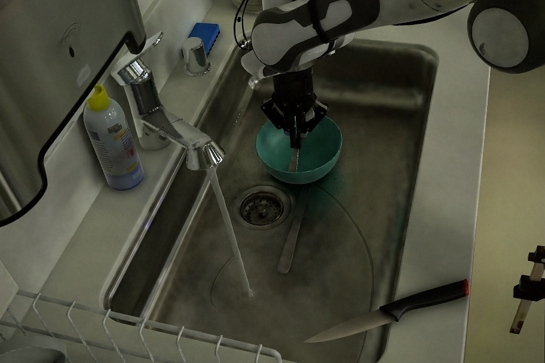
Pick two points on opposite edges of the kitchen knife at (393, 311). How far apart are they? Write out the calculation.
Physical size ≈ 23.5 cm
Edge pixels: (310, 342), (468, 284)
Apparent size = sqrt((468 - 310)^2 + (342 - 284)^2) = 168 px
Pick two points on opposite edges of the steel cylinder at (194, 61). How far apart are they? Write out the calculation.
Physical size ≈ 8.0 cm
Edge pixels: (187, 38), (200, 76)
Apparent size = sqrt((200 - 187)^2 + (76 - 38)^2) = 40 px
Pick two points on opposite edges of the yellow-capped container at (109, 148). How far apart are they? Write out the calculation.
Physical size ≈ 6.3 cm
Edge pixels: (95, 151), (132, 139)
Apparent size = sqrt((132 - 95)^2 + (151 - 139)^2) = 39 px
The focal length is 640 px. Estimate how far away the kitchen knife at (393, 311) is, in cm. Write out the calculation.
Distance from the camera = focal length * physical size / apparent size = 640 * 23.5 / 168 = 89.5 cm
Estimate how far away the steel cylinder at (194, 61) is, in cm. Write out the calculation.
Distance from the camera = focal length * physical size / apparent size = 640 * 8.0 / 40 = 128.0 cm
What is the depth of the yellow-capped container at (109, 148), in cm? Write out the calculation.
Distance from the camera = focal length * physical size / apparent size = 640 * 6.3 / 39 = 103.4 cm
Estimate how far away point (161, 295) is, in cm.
111.2
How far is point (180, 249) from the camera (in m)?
1.175
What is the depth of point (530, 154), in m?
2.233
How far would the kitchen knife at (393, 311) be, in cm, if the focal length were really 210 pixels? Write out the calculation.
Distance from the camera = focal length * physical size / apparent size = 210 * 23.5 / 168 = 29.4 cm
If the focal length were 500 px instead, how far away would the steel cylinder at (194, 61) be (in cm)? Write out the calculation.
Distance from the camera = focal length * physical size / apparent size = 500 * 8.0 / 40 = 100.0 cm
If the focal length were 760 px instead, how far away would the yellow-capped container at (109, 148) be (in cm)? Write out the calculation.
Distance from the camera = focal length * physical size / apparent size = 760 * 6.3 / 39 = 122.8 cm
